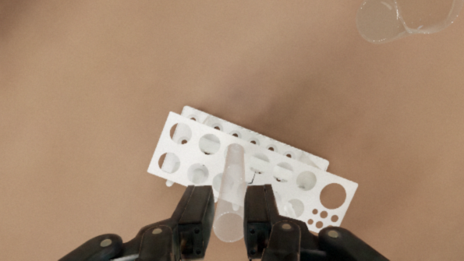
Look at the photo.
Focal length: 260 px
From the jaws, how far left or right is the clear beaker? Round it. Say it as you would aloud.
right by twenty-three centimetres
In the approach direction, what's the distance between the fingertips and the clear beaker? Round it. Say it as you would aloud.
twenty-two centimetres
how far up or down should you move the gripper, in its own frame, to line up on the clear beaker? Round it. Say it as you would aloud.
up by eighteen centimetres
